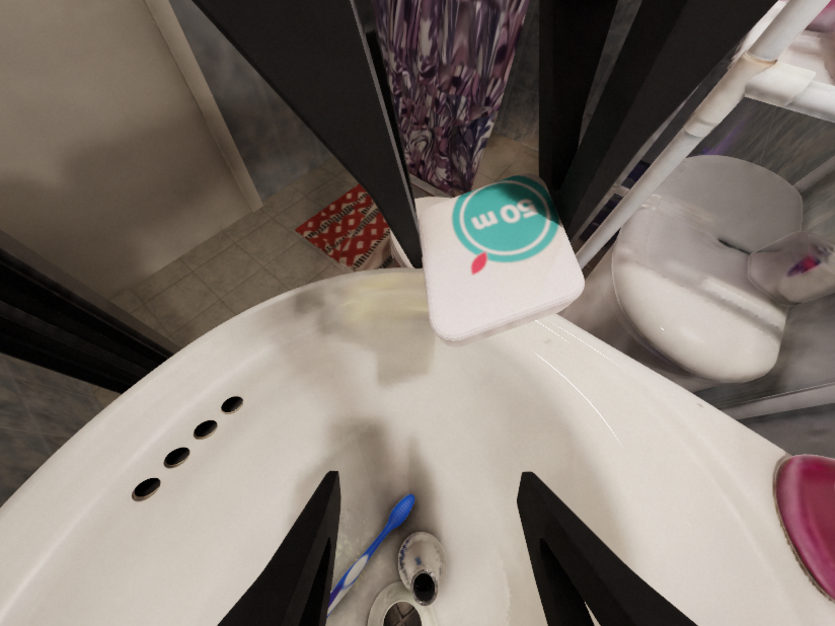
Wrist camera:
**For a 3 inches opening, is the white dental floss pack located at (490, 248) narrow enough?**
Yes

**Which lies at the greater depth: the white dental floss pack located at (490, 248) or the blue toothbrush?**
The blue toothbrush

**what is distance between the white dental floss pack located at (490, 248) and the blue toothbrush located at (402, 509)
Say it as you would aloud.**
Twelve inches

